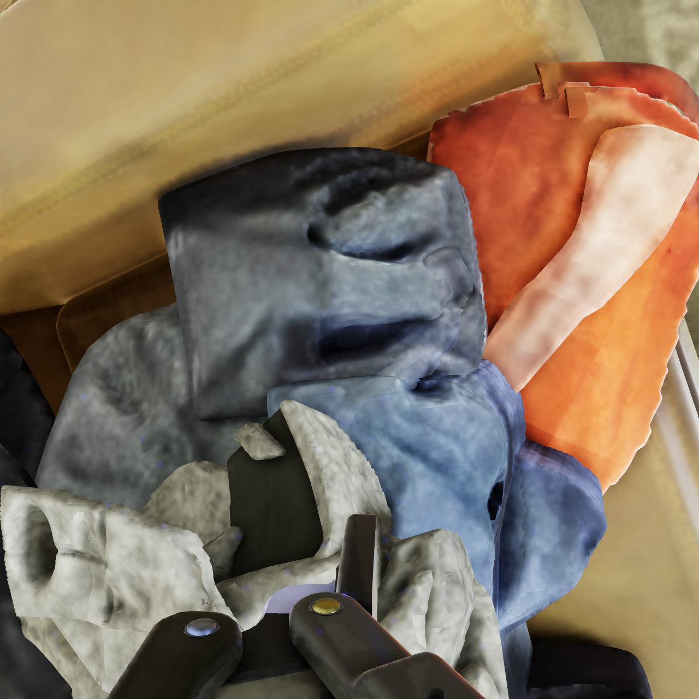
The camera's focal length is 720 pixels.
I want to know how far point column 512, row 590 is from the camera. Tell me briefly. Answer: About 43.0 cm.
Need depth of point column 124, row 201 from the camera. Answer in a sentence. Answer: The camera is 47.0 cm from point column 124, row 201.
which of point column 15, row 675 and point column 620, row 145 does the camera see from farther away
Answer in a sentence. Answer: Point column 620, row 145 is further away.
quick q: point column 331, row 450 farther from cam than point column 268, row 115? (Y/N) Answer: N
How much is the distance from point column 268, row 115 to point column 124, row 201? Tell me briefly. Answer: Around 12.8 cm, point to point.
If you measured straight from point column 15, row 675 to point column 348, row 457 with a ruler, what would you get? Answer in a sentence. Answer: They're about 22.8 cm apart.
For this image, determine the depth of point column 348, row 457. Answer in a sentence. Answer: It's about 33.2 cm away.
